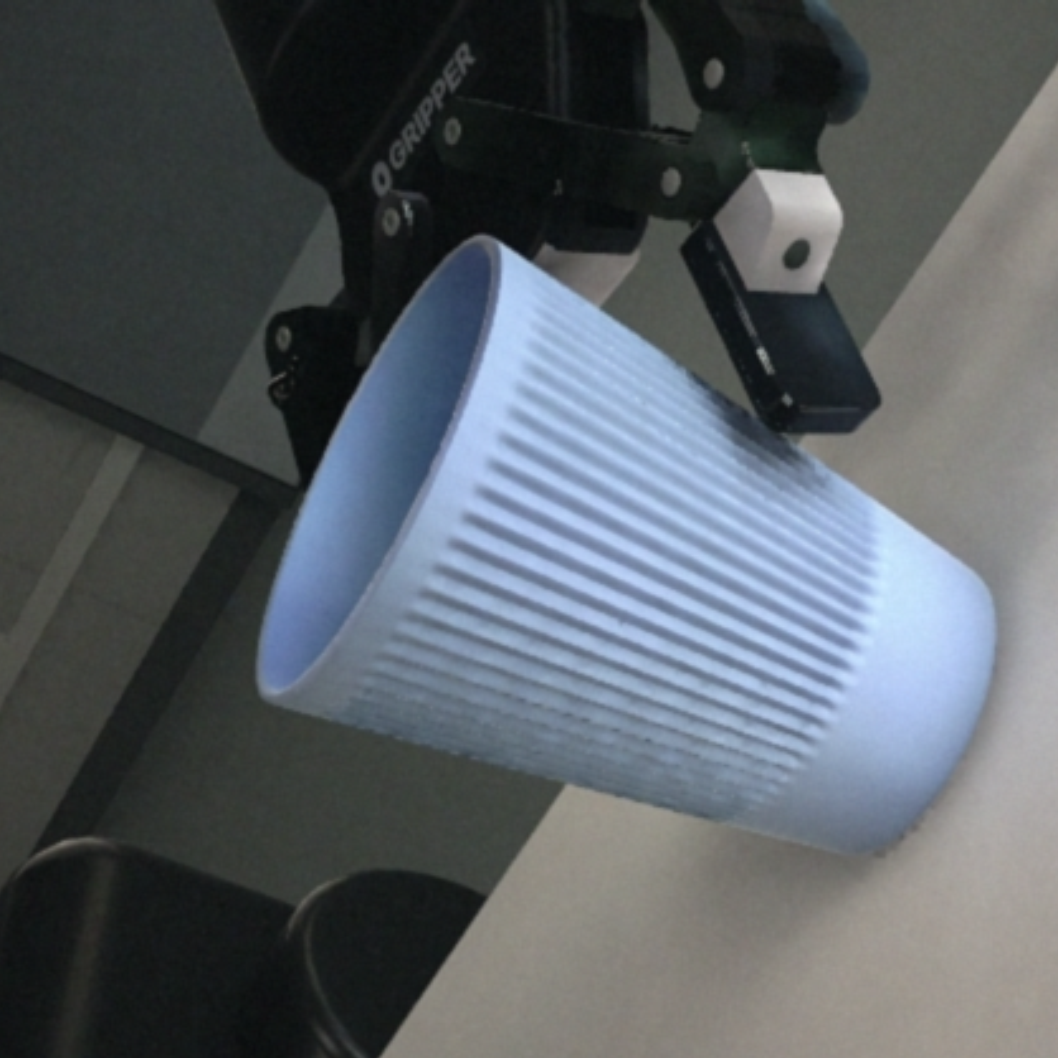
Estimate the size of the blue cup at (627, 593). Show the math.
Physical size ~ 12.4 cm
Edges: (329, 444), (958, 759)
Apparent size = sqrt((958 - 329)**2 + (759 - 444)**2) = 703 px
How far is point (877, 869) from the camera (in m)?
0.39
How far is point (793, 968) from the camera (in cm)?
40.5
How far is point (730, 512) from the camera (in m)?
0.36
